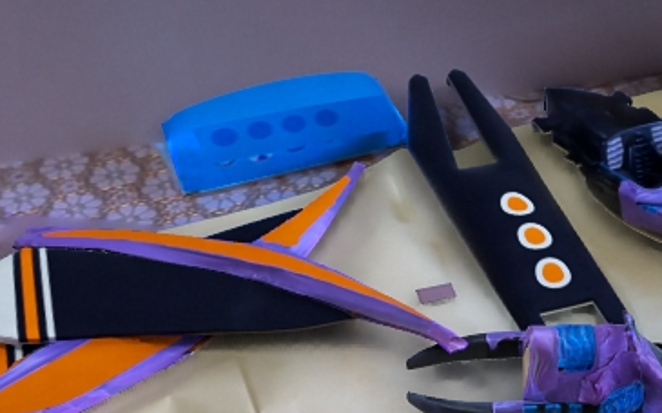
i need the depth for pixel x=0, y=259
Use m. A rough figure will do. Format: JSON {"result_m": 0.85}
Could you check if pixel x=548, y=37 is closer to the camera than 2 m? Format: JSON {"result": true}
Find the distance between pixel x=548, y=37 and pixel x=320, y=24. Use m. A rough figure will do. Format: JSON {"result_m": 0.21}
Let me know the depth of pixel x=211, y=22. Use m. A rough figure will do. Format: JSON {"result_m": 1.11}
Which is the closer of the two, pixel x=269, y=294 or pixel x=563, y=125? Format: JSON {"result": "pixel x=269, y=294"}
What depth does the camera see pixel x=320, y=24 at, in m? A rough figure will do. Format: JSON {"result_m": 1.09}
Find the depth of pixel x=26, y=76. Use m. A rough figure will do. Format: JSON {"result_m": 1.06}
